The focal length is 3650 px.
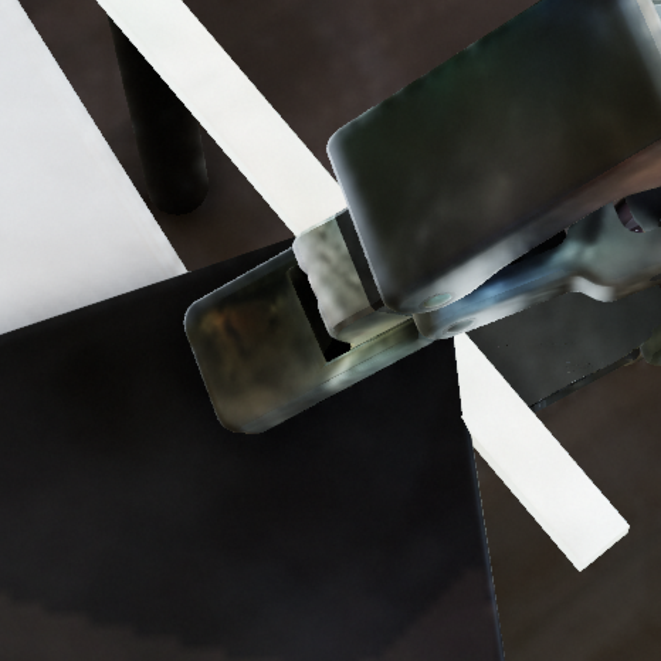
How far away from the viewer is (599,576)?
1.250 meters

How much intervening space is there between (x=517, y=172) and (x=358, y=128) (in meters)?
0.028

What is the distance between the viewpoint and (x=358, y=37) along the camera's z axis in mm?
1300

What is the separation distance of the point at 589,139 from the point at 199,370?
0.110m

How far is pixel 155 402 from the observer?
58.2cm

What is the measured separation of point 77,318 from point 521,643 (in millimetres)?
676

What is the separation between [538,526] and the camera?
4.118 ft

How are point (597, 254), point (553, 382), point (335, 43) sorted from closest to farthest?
point (597, 254) < point (553, 382) < point (335, 43)

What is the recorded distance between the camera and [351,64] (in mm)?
1298

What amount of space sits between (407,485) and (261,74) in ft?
2.393

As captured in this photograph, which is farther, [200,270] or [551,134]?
[200,270]

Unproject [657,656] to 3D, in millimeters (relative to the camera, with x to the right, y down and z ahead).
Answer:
(111, 111, 1243)

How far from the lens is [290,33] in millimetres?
1301

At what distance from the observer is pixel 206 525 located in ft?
1.893

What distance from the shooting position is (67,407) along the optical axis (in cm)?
58.2

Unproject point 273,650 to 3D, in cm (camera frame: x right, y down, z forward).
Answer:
(-0.9, 5.0, 57.2)

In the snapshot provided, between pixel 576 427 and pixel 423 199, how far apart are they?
758mm

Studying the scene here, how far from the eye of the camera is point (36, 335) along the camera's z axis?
586 mm

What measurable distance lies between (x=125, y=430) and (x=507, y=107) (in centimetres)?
10.8

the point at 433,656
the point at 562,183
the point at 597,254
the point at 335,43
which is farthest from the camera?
the point at 335,43

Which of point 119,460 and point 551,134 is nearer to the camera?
point 551,134

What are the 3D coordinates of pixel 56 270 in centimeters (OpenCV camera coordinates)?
(-4.5, -1.0, 59.5)

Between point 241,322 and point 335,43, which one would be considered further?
point 335,43
